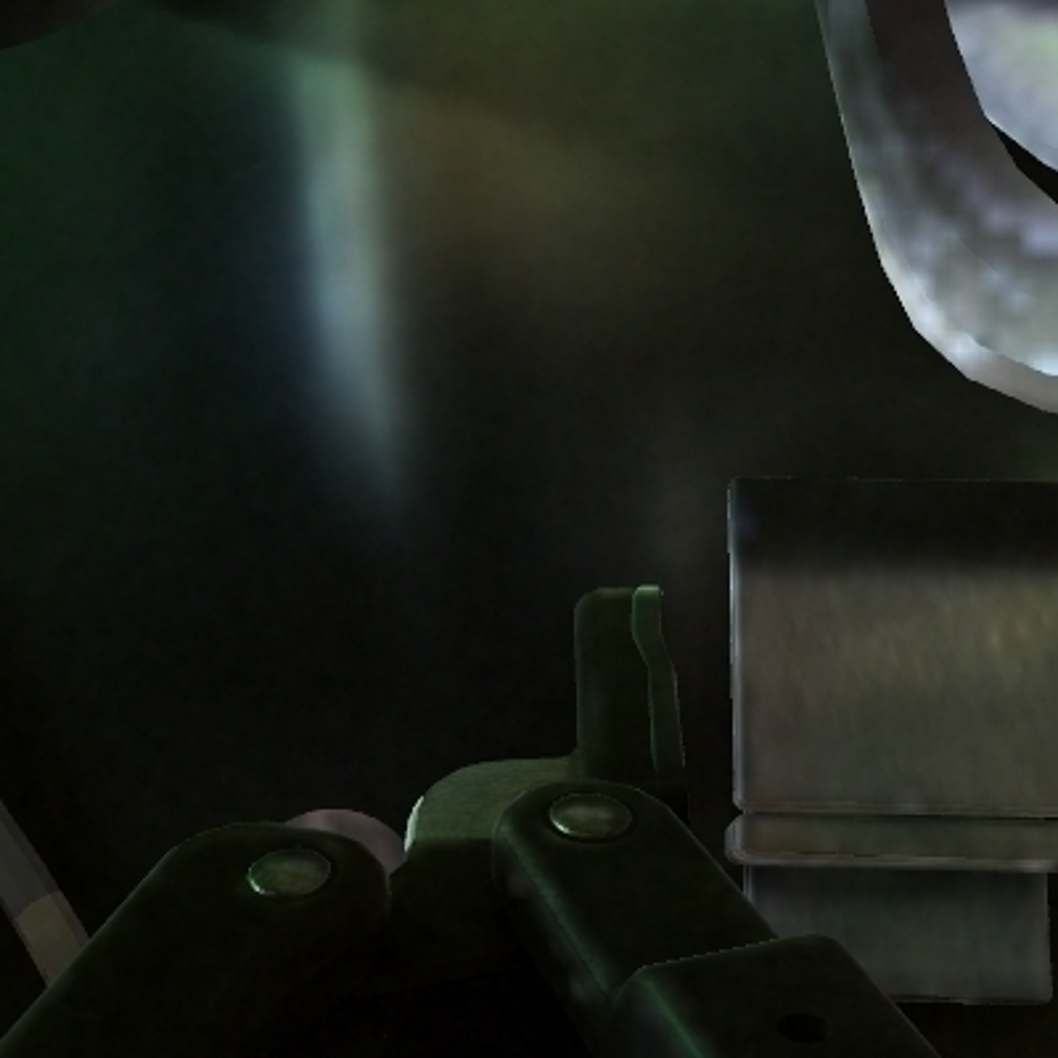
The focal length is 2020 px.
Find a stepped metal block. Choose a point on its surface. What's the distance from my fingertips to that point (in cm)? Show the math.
Where the fingertips would meet: at (923, 682), depth ≈ 16.9 cm
Stepped metal block: at (932, 638), depth ≈ 18.6 cm
Ahead = object depth − fingertip depth = 18.6 − 16.9 = 1.7 cm
Right of the fingertips ≈ 0.5 cm
Down from the fingertips ≈ -0.3 cm
Total distance = √(ahead² + right² + down²) = √(1.7² + 0.5² + (-0.3)²) = 1.8 cm
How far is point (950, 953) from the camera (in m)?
0.187
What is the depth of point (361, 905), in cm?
11.4
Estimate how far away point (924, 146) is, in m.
0.104
